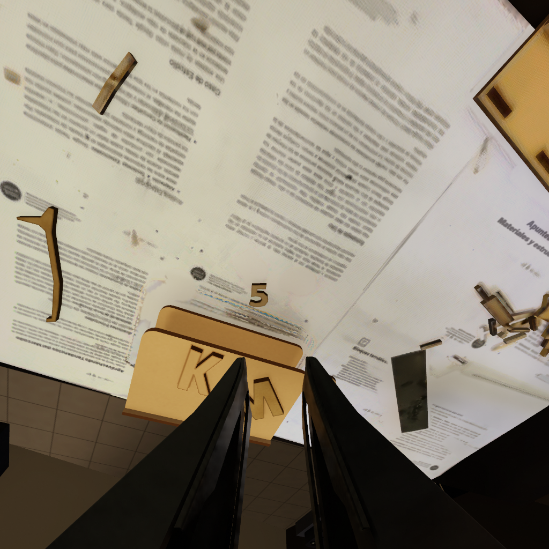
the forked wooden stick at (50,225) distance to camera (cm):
12
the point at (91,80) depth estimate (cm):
10
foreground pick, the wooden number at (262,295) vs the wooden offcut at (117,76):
wooden offcut
